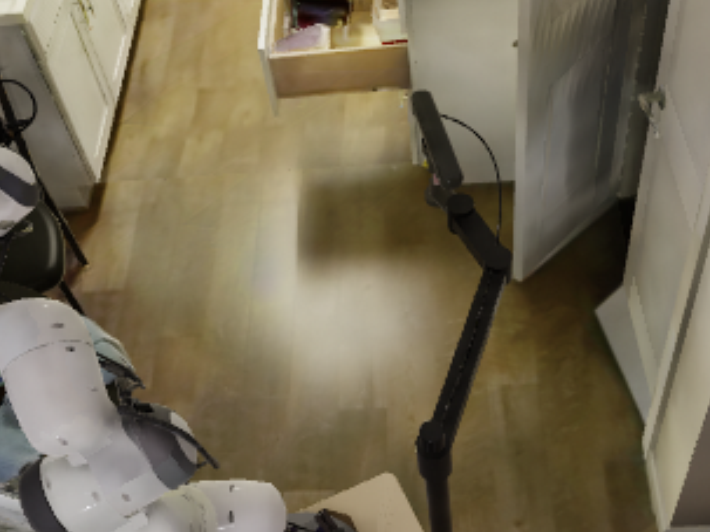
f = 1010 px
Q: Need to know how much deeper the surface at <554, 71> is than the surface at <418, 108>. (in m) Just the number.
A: 1.24
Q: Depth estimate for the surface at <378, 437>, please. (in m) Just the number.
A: 2.98
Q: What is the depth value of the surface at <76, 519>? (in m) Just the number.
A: 1.16
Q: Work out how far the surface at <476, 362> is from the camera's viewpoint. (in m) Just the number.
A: 1.29
